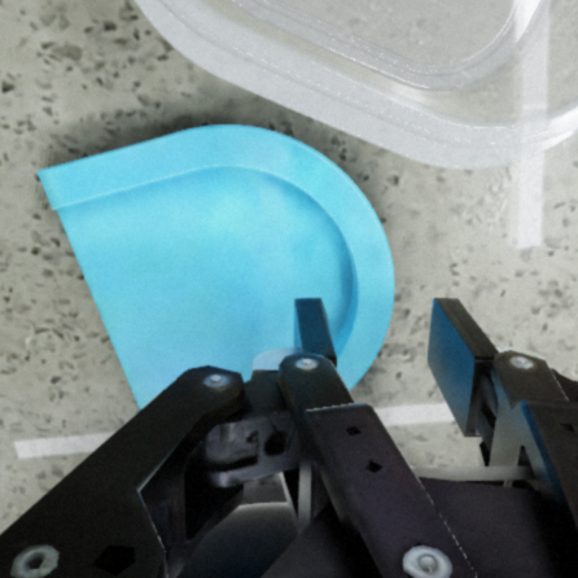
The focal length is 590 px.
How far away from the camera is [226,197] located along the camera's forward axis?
0.19m

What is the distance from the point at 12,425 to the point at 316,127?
15.7 centimetres

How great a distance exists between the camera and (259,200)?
0.19 m

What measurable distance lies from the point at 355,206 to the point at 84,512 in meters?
0.12

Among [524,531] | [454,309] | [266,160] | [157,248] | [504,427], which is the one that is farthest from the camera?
[157,248]

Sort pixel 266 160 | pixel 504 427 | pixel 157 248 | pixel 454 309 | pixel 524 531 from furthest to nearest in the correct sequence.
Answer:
pixel 157 248, pixel 266 160, pixel 454 309, pixel 504 427, pixel 524 531

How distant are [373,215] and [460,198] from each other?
0.03 m

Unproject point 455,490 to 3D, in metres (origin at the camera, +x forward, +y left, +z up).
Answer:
(0.092, -0.026, -0.032)

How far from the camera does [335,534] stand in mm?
85

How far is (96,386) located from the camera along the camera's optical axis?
22.0 cm

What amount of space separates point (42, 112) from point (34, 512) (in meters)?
0.14

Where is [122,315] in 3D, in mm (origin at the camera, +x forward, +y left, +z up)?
(207, 58, -9)

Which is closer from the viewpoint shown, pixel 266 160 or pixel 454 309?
pixel 454 309

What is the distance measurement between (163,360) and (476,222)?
12.0 cm

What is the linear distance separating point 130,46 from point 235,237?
67mm

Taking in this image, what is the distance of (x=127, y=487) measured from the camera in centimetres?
8.7

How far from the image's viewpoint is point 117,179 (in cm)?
18.0

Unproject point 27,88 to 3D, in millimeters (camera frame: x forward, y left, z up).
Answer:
(183, 81, 62)

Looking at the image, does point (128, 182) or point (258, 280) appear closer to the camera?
point (128, 182)

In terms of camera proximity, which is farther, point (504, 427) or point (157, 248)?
point (157, 248)

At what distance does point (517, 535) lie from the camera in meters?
0.08

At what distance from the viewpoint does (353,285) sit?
203 mm

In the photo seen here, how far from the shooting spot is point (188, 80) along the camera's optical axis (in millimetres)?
183
